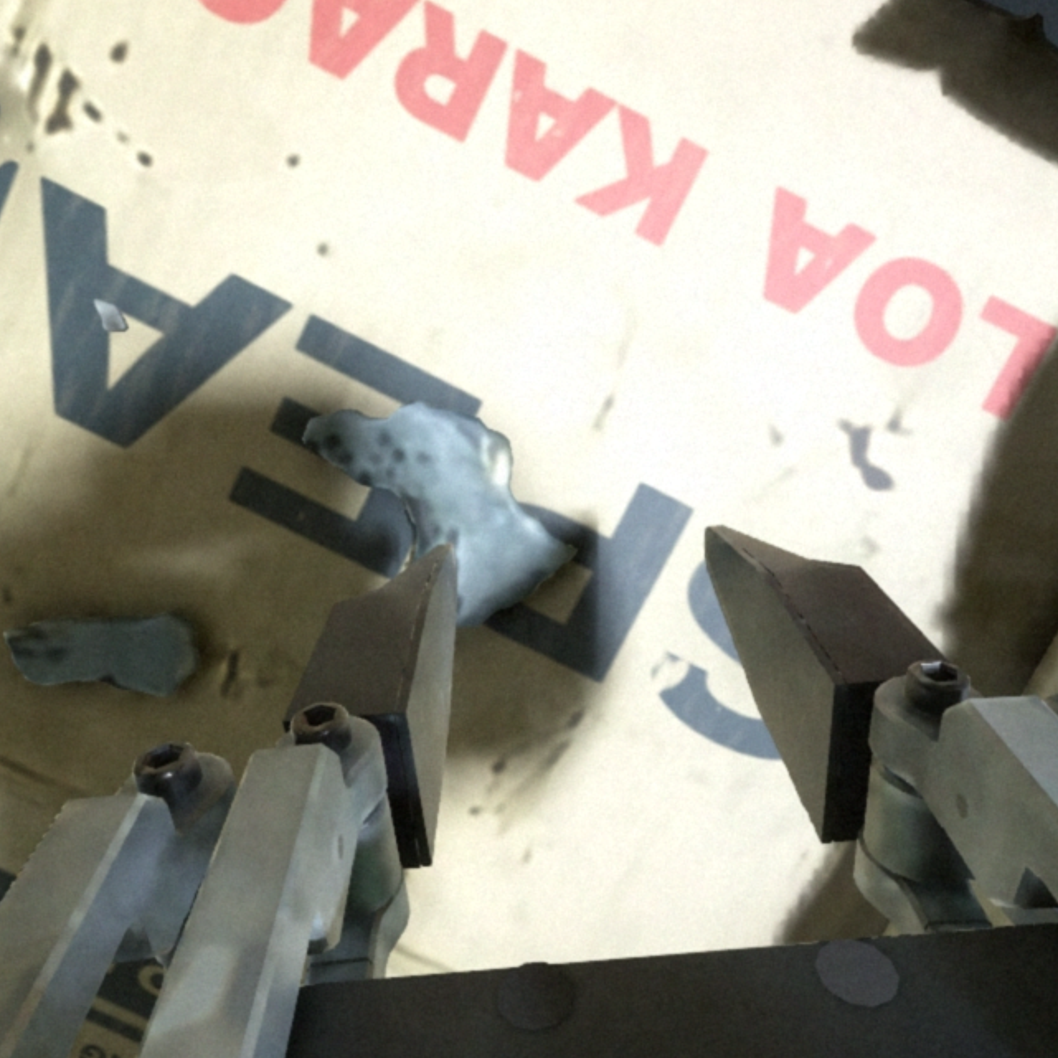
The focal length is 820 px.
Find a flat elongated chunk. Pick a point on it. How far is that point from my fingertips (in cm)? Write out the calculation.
Where the fingertips would meet: pixel (580, 550), depth ≈ 14.0 cm
Flat elongated chunk: pixel (58, 657), depth ≈ 19.0 cm
Ahead = object depth - fingertip depth = 19.0 - 14.0 = 5.0 cm
Right of the fingertips ≈ -11.7 cm
Down from the fingertips ≈ 2.5 cm
Distance = √(ahead² + right² + down²) = √(5.0² + (-11.7)² + 2.5²) = 13.0 cm
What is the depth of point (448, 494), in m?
0.184
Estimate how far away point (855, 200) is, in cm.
18.0
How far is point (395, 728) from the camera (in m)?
0.082
